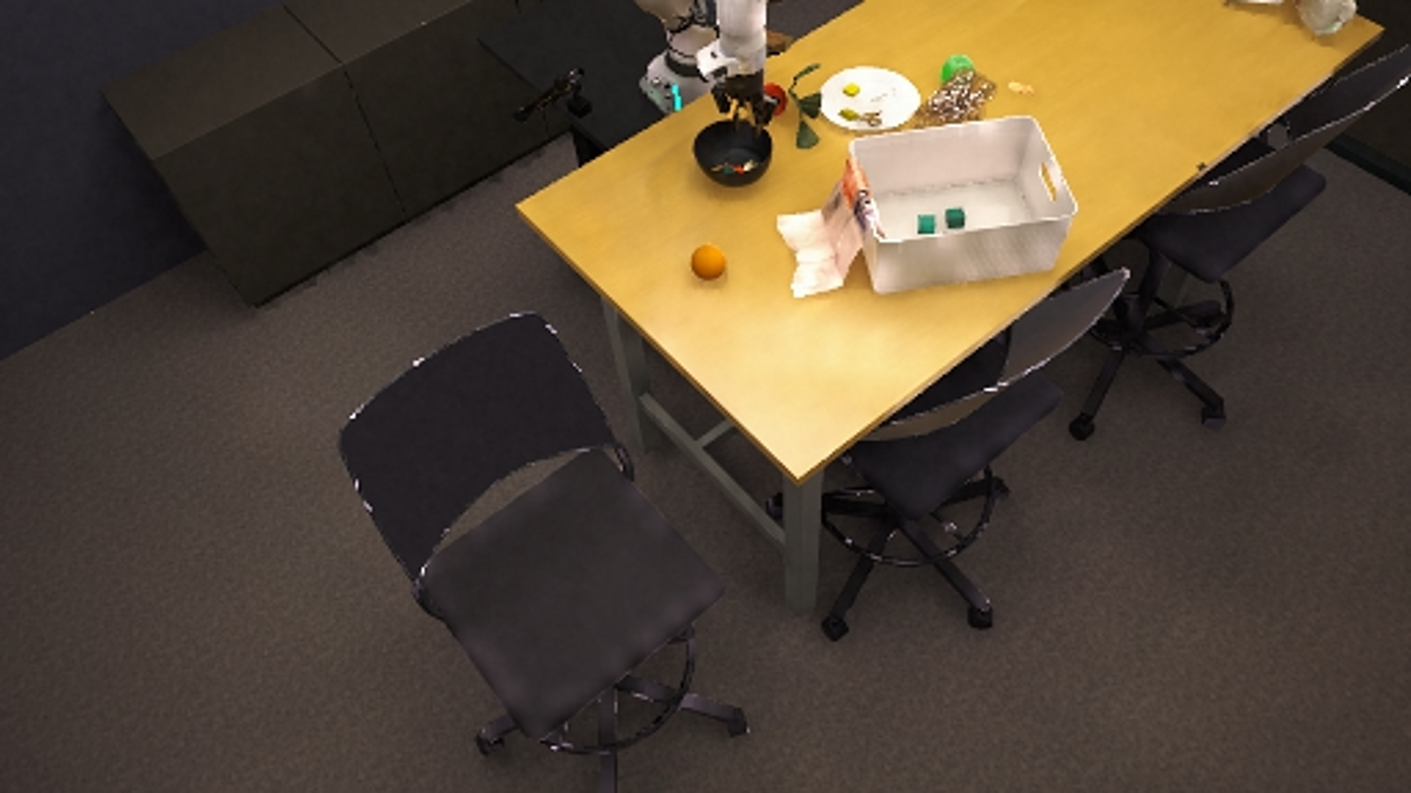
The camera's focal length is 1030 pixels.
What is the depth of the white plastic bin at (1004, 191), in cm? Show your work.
Physical size ≈ 32.6 cm
Edges: (955, 124), (977, 280)
Size in pixels = √((977 - 955)² + (280 - 124)²) = 158 px
Depth = focal length · physical size / size in pixels = 1030 · 32.6 / 158 = 212.5 cm
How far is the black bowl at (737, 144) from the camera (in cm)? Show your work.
Physical size ≈ 16.7 cm
Edges: (694, 152), (770, 152)
Size in pixels = 770 - 694 = 76 px
Depth = focal length · physical size / size in pixels = 1030 · 16.7 / 76 = 226.3 cm
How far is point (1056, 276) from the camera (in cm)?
202.6
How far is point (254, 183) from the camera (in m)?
3.11
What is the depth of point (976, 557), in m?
2.78
